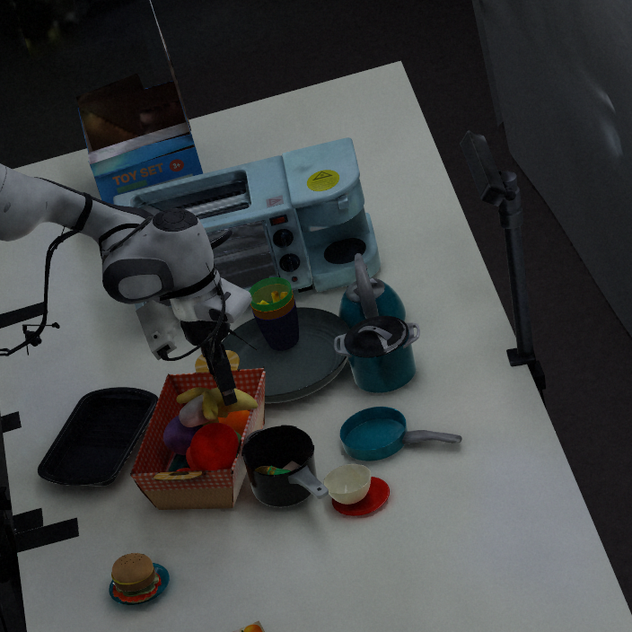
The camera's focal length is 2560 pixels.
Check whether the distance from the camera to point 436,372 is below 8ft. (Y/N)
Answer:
N.
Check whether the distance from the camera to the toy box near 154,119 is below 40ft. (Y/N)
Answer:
Y.
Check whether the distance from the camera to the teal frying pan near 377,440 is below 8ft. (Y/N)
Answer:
N.
